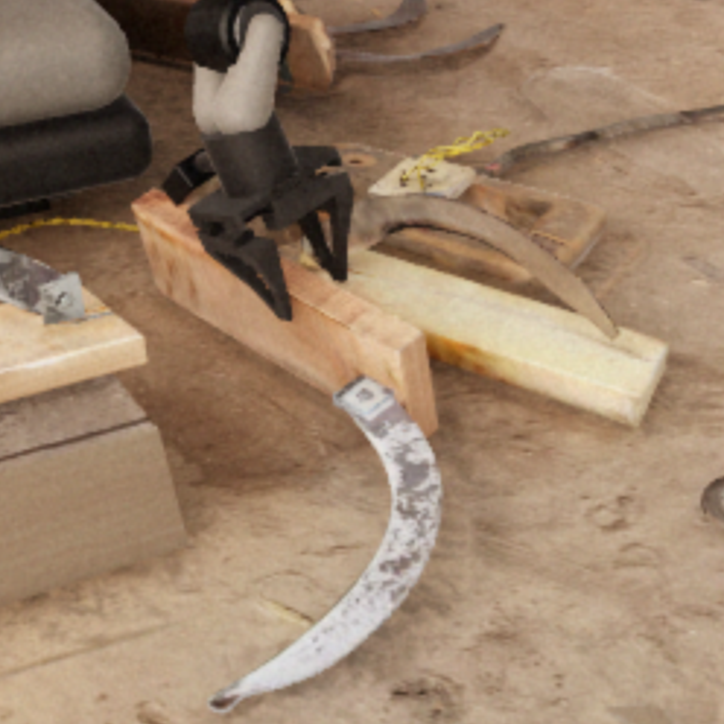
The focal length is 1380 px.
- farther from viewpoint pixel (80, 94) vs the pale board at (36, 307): pixel (80, 94)
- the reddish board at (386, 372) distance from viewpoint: 38.6 in
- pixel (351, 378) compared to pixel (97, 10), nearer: pixel (351, 378)
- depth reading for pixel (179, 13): 61.3 in
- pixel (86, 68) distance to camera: 46.9 in
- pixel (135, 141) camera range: 48.8 in
